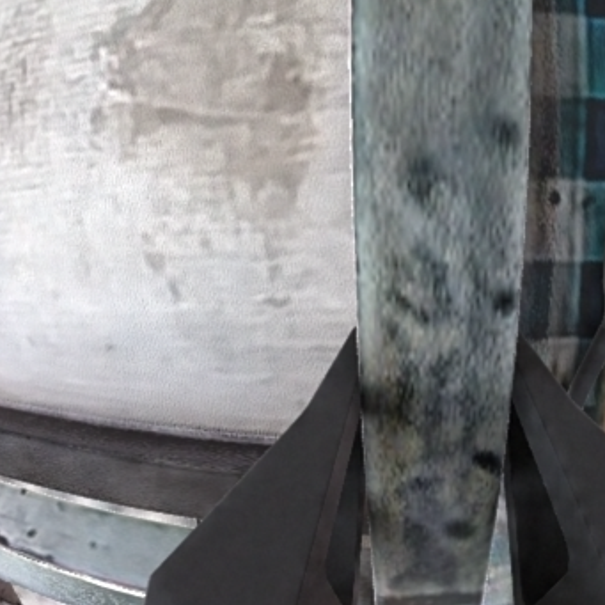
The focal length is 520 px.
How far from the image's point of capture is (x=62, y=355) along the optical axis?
8.67 inches

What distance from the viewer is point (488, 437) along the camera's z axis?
0.09 m

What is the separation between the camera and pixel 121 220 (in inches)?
7.65

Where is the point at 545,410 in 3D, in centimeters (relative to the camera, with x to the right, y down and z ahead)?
(4.0, 1.9, 7.9)

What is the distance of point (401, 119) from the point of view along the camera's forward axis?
0.249 feet

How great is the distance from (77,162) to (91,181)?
1.0cm

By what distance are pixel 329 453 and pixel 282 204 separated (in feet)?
0.38

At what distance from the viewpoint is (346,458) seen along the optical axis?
8.6 centimetres

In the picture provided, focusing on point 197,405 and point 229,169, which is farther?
point 197,405

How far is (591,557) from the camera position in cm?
5.3

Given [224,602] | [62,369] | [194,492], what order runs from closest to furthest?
[224,602] → [194,492] → [62,369]

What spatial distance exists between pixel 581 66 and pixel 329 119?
8.6 centimetres

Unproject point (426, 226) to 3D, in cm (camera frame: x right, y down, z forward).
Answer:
(2.0, -1.2, 8.1)

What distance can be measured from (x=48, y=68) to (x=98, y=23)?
0.03 meters

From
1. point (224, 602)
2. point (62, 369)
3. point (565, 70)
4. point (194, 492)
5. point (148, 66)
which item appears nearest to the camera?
point (224, 602)

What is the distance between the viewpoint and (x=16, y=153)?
0.20 metres

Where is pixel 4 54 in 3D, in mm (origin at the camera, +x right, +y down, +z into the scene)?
(-135, -101, 185)

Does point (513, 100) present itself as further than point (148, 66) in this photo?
No

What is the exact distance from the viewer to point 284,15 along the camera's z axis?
15.9cm

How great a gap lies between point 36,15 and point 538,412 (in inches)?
8.94

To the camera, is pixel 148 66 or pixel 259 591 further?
pixel 148 66

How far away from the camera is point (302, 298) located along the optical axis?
7.38 inches
